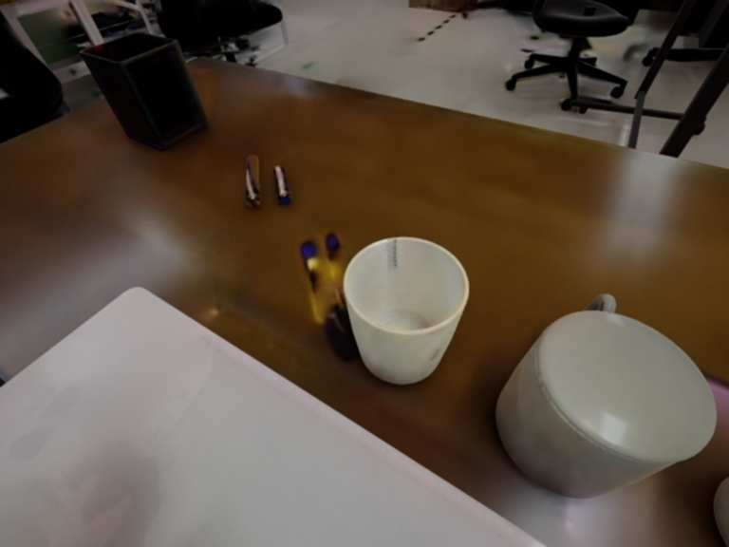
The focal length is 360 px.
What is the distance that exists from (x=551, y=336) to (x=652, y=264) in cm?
23.9

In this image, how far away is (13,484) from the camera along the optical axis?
0.22 metres

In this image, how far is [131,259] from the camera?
38.4 centimetres

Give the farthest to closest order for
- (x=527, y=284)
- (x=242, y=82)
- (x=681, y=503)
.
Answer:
1. (x=242, y=82)
2. (x=527, y=284)
3. (x=681, y=503)

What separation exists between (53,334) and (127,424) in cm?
15.7

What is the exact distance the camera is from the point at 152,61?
0.47 metres

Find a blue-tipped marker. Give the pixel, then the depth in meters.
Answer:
[284,187], 0.431 meters

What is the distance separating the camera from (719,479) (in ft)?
0.76

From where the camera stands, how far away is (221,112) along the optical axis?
0.60m

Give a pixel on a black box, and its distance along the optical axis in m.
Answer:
(173,116), 0.518 m

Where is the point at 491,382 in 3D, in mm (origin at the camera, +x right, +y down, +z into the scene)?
(100, 85, 281)

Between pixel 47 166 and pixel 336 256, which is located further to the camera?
pixel 47 166

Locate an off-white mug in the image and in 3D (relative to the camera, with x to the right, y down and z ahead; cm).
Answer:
(580, 465), at (11.3, 10.1, 18.7)

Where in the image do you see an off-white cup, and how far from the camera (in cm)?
(425, 295), 29.0 cm

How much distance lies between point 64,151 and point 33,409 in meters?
0.46

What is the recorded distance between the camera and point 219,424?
238 mm

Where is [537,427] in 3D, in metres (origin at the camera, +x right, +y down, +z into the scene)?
(0.096, 0.086, 0.199)

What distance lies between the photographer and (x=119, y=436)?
0.772 ft

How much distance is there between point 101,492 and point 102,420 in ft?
0.15

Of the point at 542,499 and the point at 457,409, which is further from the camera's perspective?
the point at 457,409

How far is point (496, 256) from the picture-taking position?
0.37m
